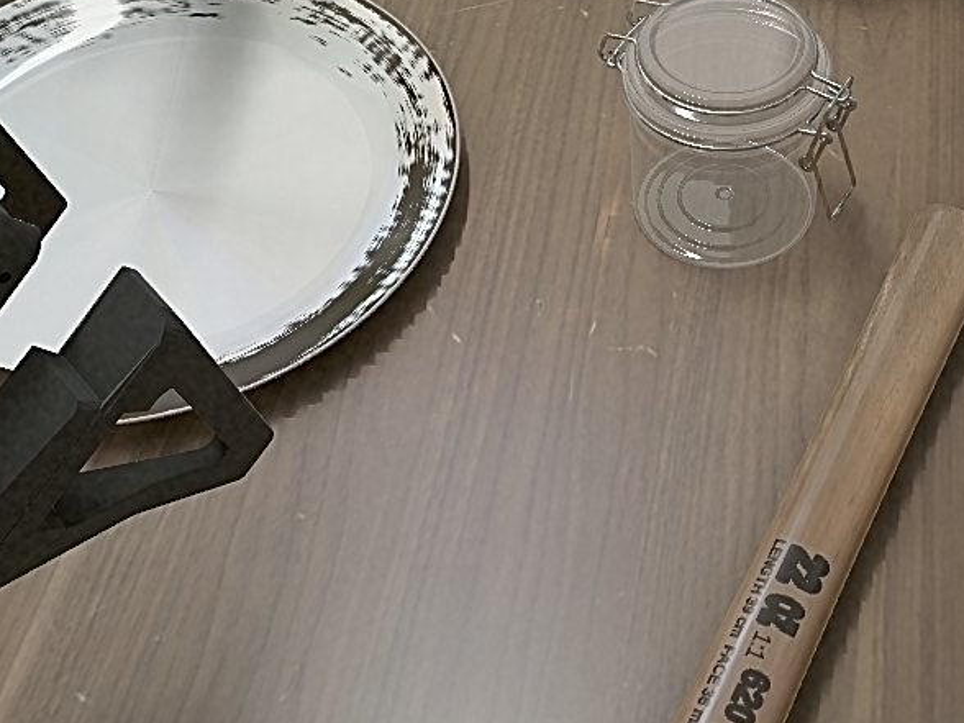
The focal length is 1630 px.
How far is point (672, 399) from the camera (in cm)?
61.5
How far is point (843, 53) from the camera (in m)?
0.738
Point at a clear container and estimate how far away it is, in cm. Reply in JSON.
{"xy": [715, 51], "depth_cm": 61.0}
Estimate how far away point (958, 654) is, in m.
0.545
